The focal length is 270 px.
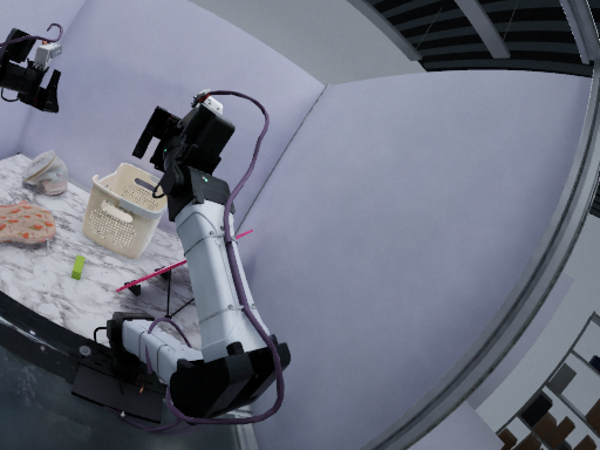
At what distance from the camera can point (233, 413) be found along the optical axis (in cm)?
50.0

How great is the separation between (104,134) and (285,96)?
801 millimetres

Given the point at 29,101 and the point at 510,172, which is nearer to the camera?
the point at 510,172

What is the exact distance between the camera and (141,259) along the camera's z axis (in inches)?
31.76

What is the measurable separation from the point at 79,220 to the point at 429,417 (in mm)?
1083

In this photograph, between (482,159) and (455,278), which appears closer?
(455,278)

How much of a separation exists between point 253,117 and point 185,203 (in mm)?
884

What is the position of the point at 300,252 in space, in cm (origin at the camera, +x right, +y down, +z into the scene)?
(0.2, 7.1, 69.6)

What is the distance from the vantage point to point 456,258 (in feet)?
1.114

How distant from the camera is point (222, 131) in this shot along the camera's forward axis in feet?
1.115

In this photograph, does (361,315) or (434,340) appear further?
(361,315)

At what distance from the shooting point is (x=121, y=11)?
0.688 meters

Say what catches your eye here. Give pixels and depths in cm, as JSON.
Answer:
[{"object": "laundry bag", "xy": [38, 225], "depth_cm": 49.4}, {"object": "cream laundry basket", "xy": [124, 217], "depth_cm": 95.4}, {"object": "white round container", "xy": [39, 175], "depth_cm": 61.3}, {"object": "whiteboard", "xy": [166, 273], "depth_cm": 79.9}]

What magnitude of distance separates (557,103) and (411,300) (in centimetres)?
40.2

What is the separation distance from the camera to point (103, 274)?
2.041ft

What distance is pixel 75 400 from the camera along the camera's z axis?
0.286 meters

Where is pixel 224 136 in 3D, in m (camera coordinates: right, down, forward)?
(-0.104, -0.122, 0.347)

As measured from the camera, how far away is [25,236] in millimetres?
445
